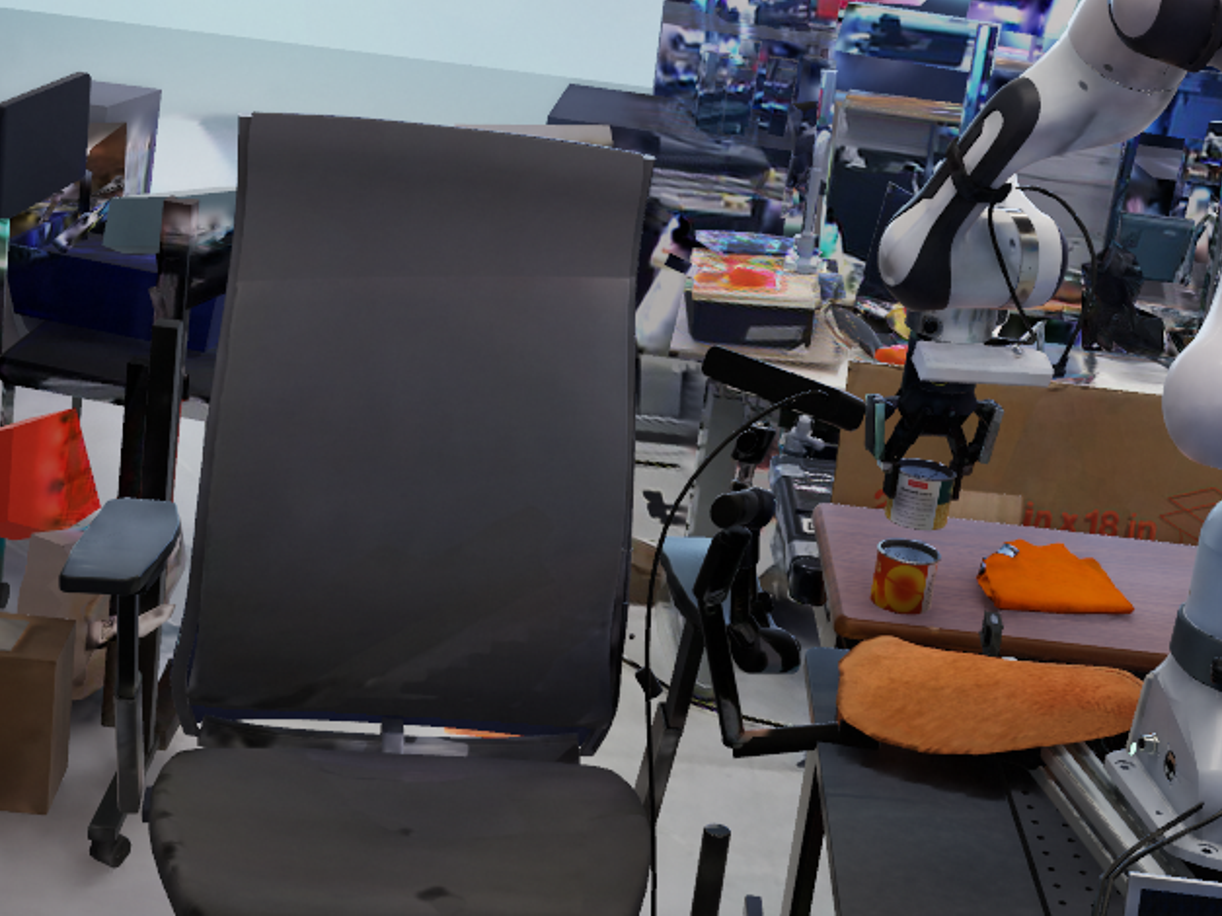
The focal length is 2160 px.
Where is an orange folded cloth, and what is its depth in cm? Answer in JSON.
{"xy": [1061, 591], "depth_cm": 227.8}
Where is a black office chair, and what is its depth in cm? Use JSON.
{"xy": [382, 482], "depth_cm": 232.5}
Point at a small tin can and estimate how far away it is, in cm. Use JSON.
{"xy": [928, 496], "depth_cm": 217.1}
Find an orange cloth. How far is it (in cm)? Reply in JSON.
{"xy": [913, 679], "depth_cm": 188.0}
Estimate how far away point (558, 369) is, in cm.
235.5
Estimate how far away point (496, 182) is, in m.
2.35
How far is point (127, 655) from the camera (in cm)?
216.0
